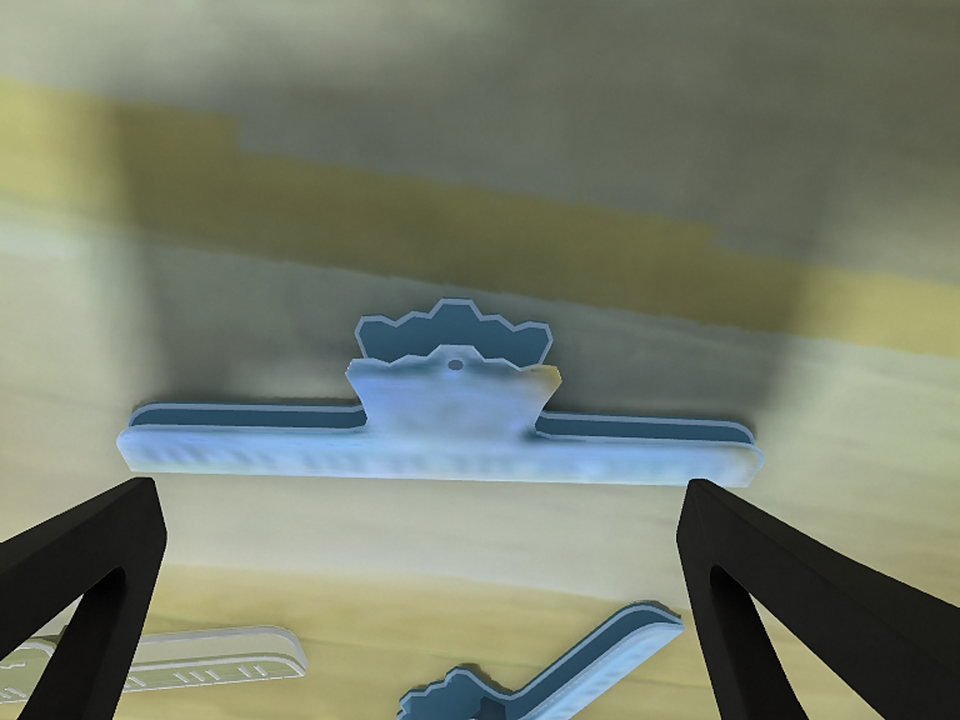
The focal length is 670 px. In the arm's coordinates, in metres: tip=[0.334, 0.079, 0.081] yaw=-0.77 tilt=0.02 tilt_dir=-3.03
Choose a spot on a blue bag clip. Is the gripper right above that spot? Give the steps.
Blue bag clip: pixel (440, 395)
Spot straight below the gripper: (431, 418)
Gap right in the picture ≈ 0.002 m
Gap up in the picture ≈ 0.007 m
Picture right, in the arm's axes = (cos(yaw), sin(yaw)) = (cos(-0.77), sin(-0.77)) = (0.718, -0.696)
Picture up, in the arm's axes = (-sin(yaw), cos(yaw)) = (0.696, 0.718)
Move = gap right × picture right + gap up × picture up = 0.002 × (0.718, -0.696) + 0.007 × (0.696, 0.718) = (0.006, 0.004) m
Target = tip + move = (0.334, 0.079) + (0.006, 0.004) = (0.340, 0.083) m
Distance to move = √(0.006² + 0.004²) = 0.007 m
Lined up (within 0.02 m)? 0.007 < 0.02, so yes
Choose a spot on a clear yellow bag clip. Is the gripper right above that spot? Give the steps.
Clear yellow bag clip: pixel (166, 670)
Spot straight below the gripper: (431, 418)
Gap right in the picture ≈ -0.071 m
Gap up in the picture ≈ -0.086 m
Picture right, in the arm's axes = (cos(yaw), sin(yaw)) = (cos(-0.77), sin(-0.77)) = (0.718, -0.696)
Picture up, in the arm's axes = (-sin(yaw), cos(yaw)) = (0.696, 0.718)
Move = gap right × picture right + gap up × picture up = -0.071 × (0.718, -0.696) + (-0.086) × (0.696, 0.718) = (-0.111, -0.012) m
Target = tip + move = (0.334, 0.079) + (-0.111, -0.012) = (0.223, 0.067) m
Distance to move = √((-0.111)² + (-0.012)²) = 0.112 m
Lined up (within 0.02 m)? 0.112 ≥ 0.02, so no
